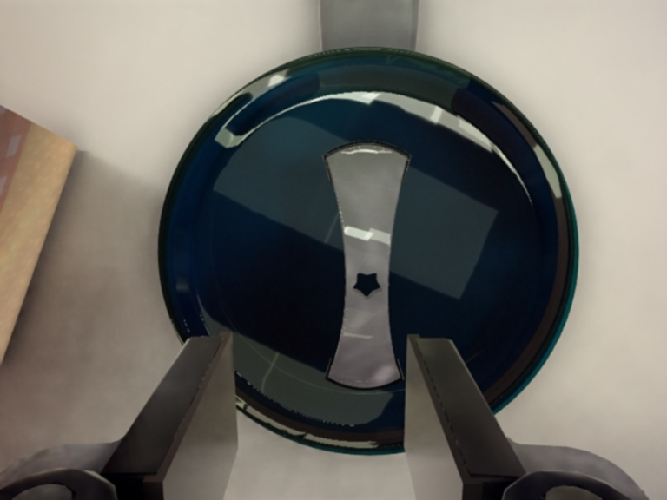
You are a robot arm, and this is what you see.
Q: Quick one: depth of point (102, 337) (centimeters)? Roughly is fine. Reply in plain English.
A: Along the camera's viewing axis, point (102, 337) is 18 cm out.
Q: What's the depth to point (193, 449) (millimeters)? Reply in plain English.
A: The camera is separated from point (193, 449) by 60 mm.
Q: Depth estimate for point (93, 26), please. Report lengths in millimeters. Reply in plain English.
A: Point (93, 26) is at a depth of 155 mm.
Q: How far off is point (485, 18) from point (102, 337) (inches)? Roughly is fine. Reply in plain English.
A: The actual distance between point (102, 337) and point (485, 18) is close to 6 in.
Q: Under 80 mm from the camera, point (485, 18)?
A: no
